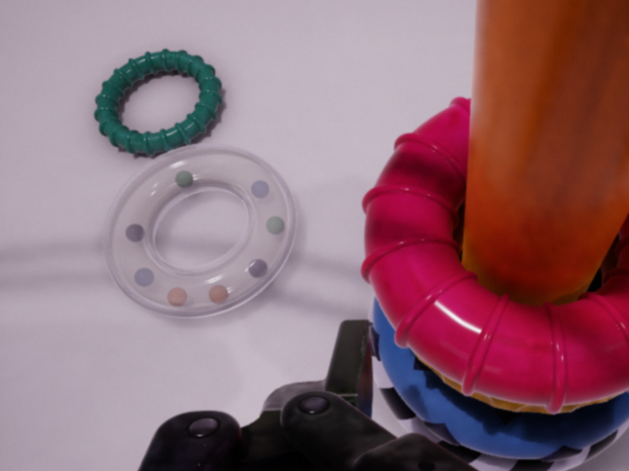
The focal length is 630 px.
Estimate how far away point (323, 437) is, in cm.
10.3
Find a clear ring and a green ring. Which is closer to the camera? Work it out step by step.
Clear ring: pixel (275, 233), depth ≈ 25.9 cm
Green ring: pixel (188, 61), depth ≈ 31.8 cm
Depths: 25.9 < 31.8
Answer: clear ring
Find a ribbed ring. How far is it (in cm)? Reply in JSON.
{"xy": [488, 337], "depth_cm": 14.7}
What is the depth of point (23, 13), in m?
0.362
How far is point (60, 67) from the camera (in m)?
0.340
